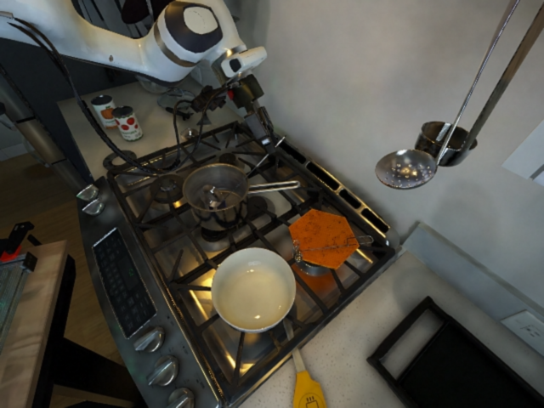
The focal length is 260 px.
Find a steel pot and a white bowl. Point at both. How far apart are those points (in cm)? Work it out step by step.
Steel pot: at (214, 173), depth ≈ 73.9 cm
White bowl: at (268, 282), depth ≈ 60.7 cm
Gap in the image plane ≈ 31.6 cm
Depth gap = 73.9 - 60.7 = 13.2 cm
Distance = √(gap in the image plane² + depth gap²) = √(31.6² + 13.2²) = 34.2 cm
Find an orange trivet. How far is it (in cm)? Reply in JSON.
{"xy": [320, 235], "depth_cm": 69.5}
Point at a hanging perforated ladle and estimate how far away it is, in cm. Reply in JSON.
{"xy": [422, 159], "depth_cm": 35.2}
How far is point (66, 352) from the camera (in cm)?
68.0
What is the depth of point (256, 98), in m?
0.559
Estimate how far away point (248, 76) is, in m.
0.546
